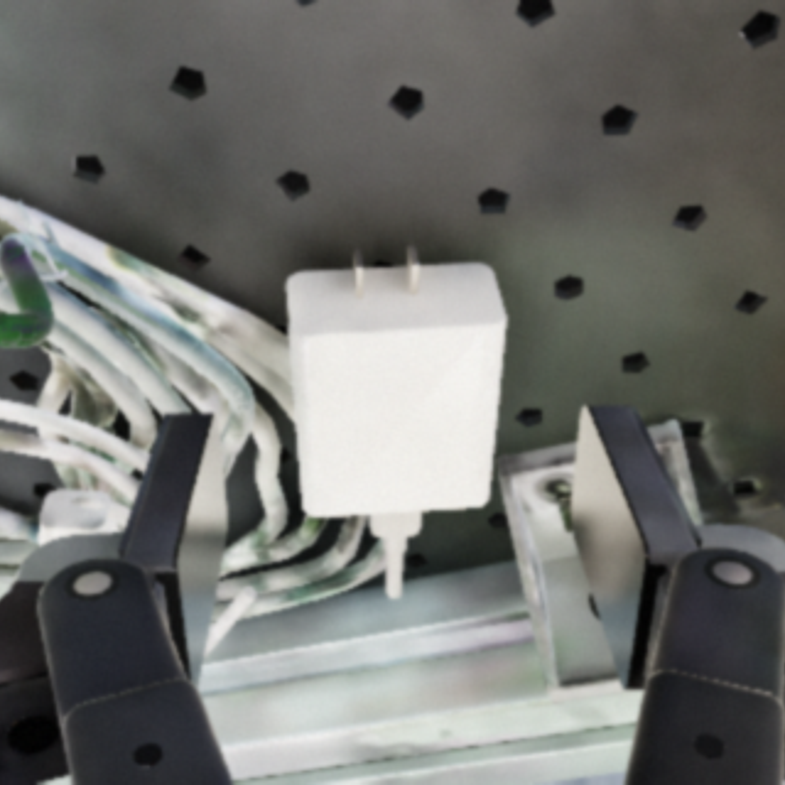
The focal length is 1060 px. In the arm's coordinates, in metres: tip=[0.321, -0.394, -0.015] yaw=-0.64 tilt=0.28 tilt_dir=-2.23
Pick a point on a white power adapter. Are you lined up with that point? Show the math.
White power adapter: at (437, 334)
Where the gripper would land: (396, 334)
Offset right in the picture ≈ 0.008 m
Offset up in the picture ≈ 0.000 m
Picture right, in the arm's axes = (cos(yaw), sin(yaw)) = (cos(-0.64), sin(-0.64)) = (0.802, -0.597)
Picture up, in the arm's axes = (-sin(yaw), cos(yaw)) = (0.597, 0.802)
Move = offset right · picture right + offset up · picture up = 0.008 · (0.802, -0.597) + 0.000 · (0.597, 0.802) = (0.006, -0.005) m
Goal = tip + move = (0.321, -0.394) + (0.006, -0.005) = (0.327, -0.399) m
Length of the move = √(0.006² + (-0.005)²) = 0.008 m
Lined up (within 0.02 m)? 0.008 < 0.02, so yes
